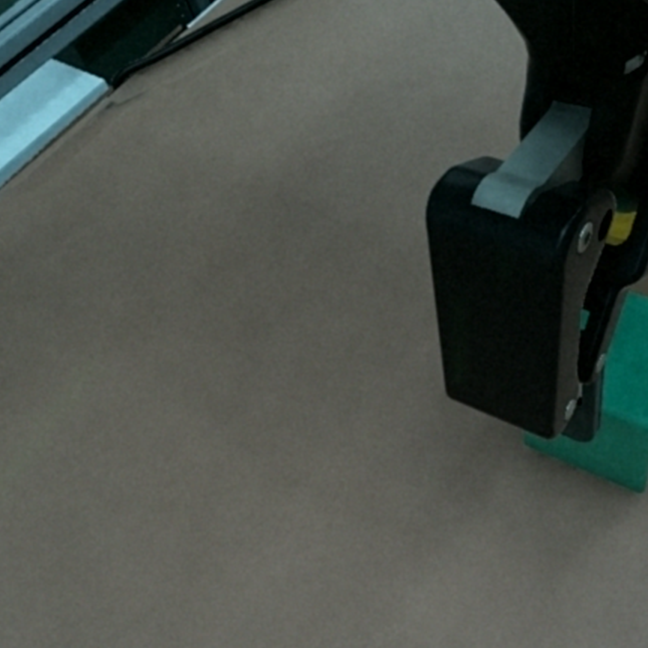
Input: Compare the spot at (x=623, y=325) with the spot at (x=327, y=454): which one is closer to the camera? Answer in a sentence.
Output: Of the spot at (x=327, y=454) and the spot at (x=623, y=325), the one nearer the lens is the spot at (x=623, y=325).
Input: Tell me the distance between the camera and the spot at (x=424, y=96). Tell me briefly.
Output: The depth of the spot at (x=424, y=96) is 44.5 centimeters.
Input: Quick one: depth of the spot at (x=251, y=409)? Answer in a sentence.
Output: From where the picture was taken, the spot at (x=251, y=409) is about 34.6 centimeters away.
